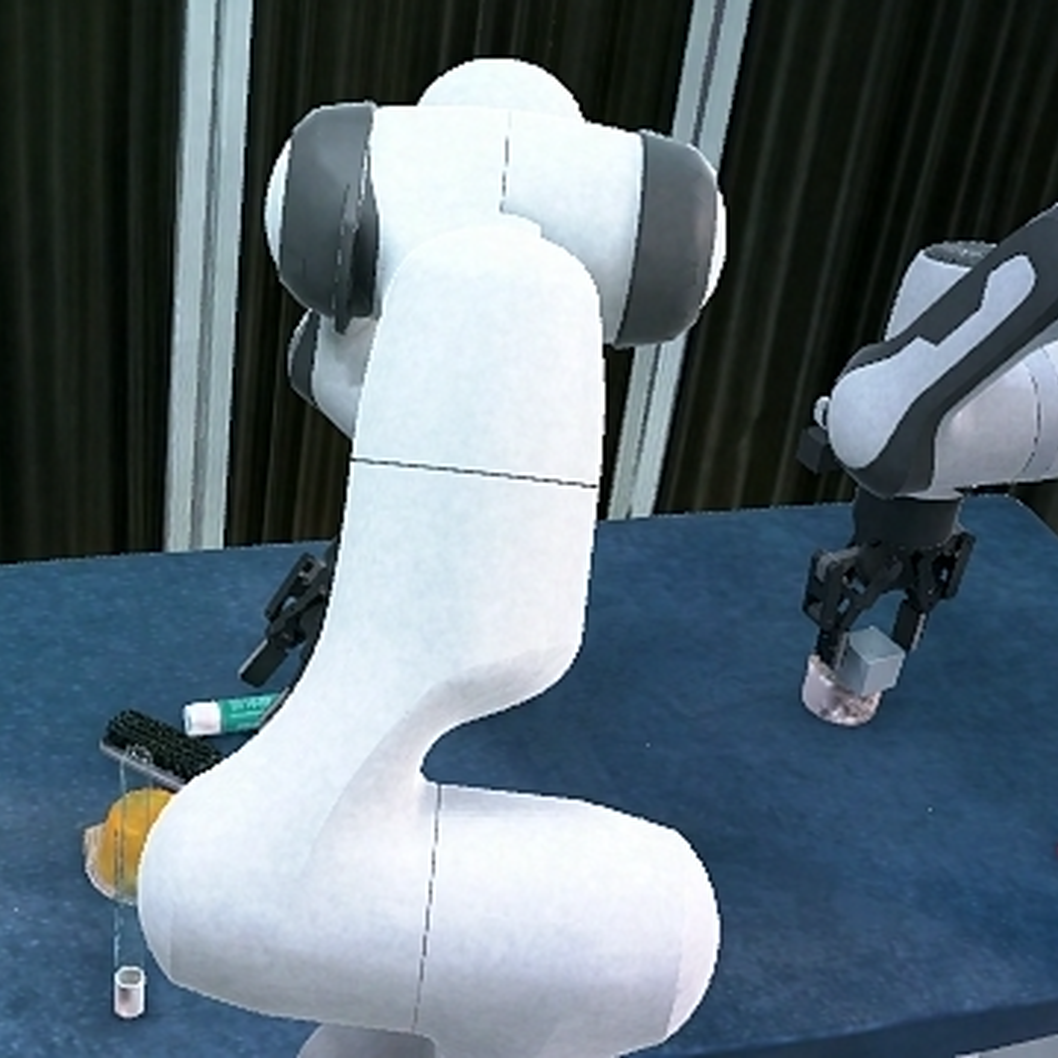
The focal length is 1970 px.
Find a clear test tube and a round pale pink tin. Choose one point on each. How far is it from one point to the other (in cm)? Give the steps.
Clear test tube: pixel (127, 909), depth ≈ 120.3 cm
Round pale pink tin: pixel (865, 709), depth ≈ 155.4 cm
Difference across the image ≈ 55.7 cm
Depth difference = 155.4 − 120.3 = 35.1 cm
Distance = √(difference across the image² + depth difference²) = √(55.7² + 35.1²) = 65.8 cm
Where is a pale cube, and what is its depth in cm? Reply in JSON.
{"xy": [871, 650], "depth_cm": 152.0}
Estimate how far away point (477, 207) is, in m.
0.897
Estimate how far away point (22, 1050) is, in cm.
122.7
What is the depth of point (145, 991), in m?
1.275
